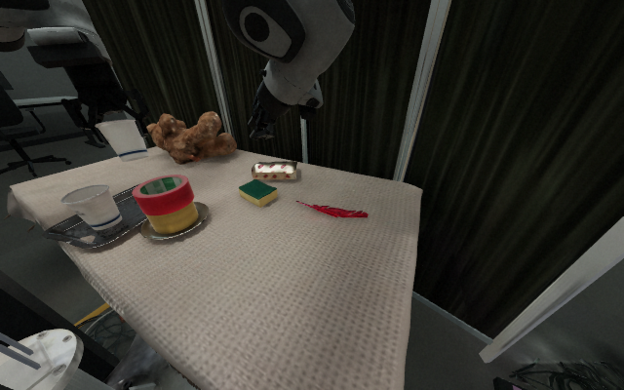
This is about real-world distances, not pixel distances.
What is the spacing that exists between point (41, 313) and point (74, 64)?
648mm

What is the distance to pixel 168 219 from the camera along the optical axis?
1.372 feet

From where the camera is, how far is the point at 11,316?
18.56 inches

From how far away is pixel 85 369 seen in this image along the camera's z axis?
0.63 meters

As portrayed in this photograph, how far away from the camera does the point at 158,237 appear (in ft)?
1.39

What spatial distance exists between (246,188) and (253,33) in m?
0.36

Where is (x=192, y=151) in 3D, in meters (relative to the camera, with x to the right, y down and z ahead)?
(-0.455, -0.165, 0.749)

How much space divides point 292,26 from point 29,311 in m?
0.89

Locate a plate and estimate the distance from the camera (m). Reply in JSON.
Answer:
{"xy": [204, 210], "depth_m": 0.501}

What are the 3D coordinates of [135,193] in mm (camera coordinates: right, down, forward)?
(-356, -3, 396)

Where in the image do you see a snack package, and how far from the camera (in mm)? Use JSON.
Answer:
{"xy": [271, 168], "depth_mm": 631}

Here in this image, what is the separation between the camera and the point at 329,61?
1.046 feet

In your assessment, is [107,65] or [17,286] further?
[17,286]

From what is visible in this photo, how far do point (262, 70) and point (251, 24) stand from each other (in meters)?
0.10

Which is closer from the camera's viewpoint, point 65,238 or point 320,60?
point 320,60

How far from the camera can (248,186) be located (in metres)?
0.56

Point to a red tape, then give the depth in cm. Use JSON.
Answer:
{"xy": [159, 195], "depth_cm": 38.8}

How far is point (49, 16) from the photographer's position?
0.37m

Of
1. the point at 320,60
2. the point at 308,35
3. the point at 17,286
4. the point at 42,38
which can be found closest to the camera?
the point at 308,35

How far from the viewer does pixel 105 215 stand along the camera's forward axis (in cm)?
43.9

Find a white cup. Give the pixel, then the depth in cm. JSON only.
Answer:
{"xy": [120, 136], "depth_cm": 44.1}
